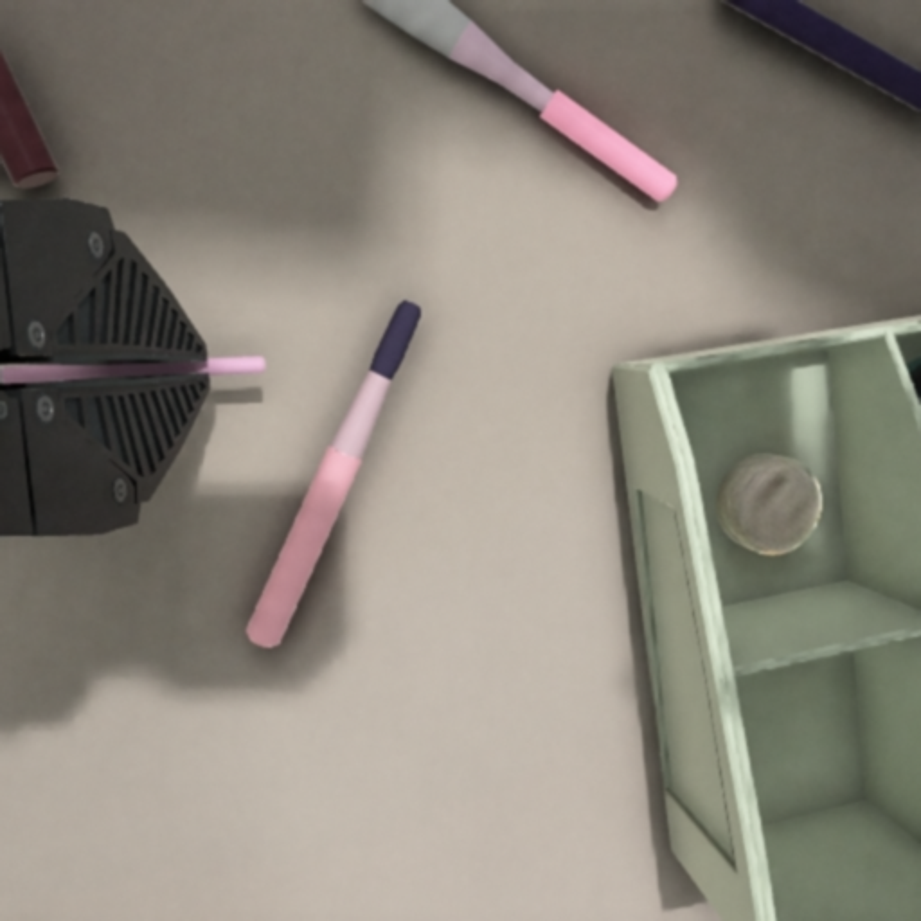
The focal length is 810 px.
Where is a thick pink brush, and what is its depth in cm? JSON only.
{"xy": [283, 574], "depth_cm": 23.7}
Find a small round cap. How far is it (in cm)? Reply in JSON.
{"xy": [756, 491], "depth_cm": 25.4}
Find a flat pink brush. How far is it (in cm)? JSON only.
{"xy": [436, 27], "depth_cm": 23.0}
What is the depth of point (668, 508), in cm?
23.6
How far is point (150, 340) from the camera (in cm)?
17.3
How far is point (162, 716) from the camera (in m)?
0.247
